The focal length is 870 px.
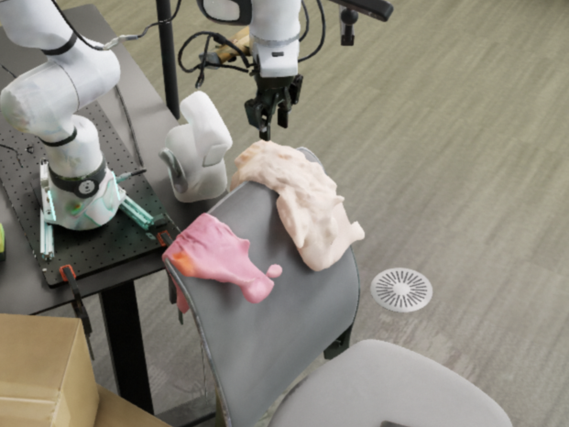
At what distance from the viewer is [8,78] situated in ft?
7.700

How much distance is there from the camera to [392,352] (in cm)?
201.7

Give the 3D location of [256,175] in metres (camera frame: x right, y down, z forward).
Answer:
(-0.056, -0.074, 1.693)

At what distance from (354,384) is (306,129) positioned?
1.697 metres

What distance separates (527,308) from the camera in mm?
2848

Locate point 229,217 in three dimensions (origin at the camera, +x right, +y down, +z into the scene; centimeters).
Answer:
(-10.3, 0.8, 163.3)

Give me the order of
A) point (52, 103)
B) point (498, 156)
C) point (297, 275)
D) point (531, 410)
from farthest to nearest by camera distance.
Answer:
point (498, 156), point (531, 410), point (297, 275), point (52, 103)

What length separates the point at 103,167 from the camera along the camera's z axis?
1.823m

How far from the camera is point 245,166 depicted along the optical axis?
173.9 centimetres

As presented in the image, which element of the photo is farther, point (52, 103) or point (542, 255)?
point (542, 255)

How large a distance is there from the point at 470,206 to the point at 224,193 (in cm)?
141.5

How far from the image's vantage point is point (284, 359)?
5.952 feet

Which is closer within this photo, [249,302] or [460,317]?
[249,302]

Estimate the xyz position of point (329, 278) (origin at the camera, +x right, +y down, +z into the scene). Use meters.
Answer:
(0.095, 0.138, 1.864)

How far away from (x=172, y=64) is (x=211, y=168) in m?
0.439

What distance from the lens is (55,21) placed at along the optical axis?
1.613m

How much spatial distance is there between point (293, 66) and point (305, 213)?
13.33 inches

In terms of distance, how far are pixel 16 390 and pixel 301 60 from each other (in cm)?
74.2

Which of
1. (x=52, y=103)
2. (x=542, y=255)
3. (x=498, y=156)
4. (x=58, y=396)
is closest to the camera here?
(x=58, y=396)

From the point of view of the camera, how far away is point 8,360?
4.864 ft

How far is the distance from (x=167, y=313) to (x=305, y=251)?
46.08 inches

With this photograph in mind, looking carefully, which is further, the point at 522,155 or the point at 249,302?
the point at 522,155

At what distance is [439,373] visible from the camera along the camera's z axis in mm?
1964
